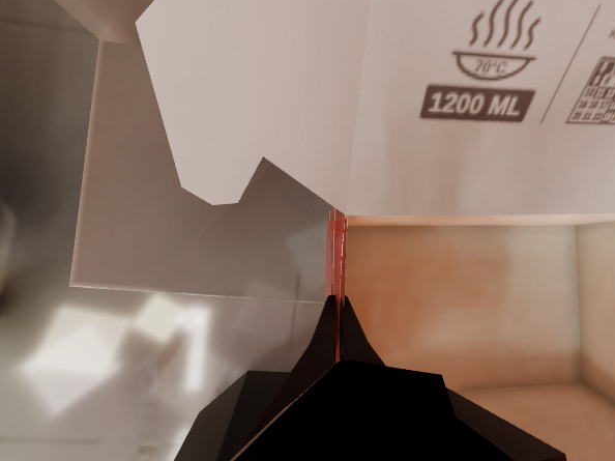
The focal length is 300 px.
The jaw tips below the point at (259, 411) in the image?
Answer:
nope
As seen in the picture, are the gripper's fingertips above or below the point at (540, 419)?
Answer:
above
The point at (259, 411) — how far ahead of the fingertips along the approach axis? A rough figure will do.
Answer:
8 cm
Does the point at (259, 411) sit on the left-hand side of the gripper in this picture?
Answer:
yep
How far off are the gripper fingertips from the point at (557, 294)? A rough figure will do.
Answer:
17 cm
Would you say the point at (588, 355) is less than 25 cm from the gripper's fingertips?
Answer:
yep
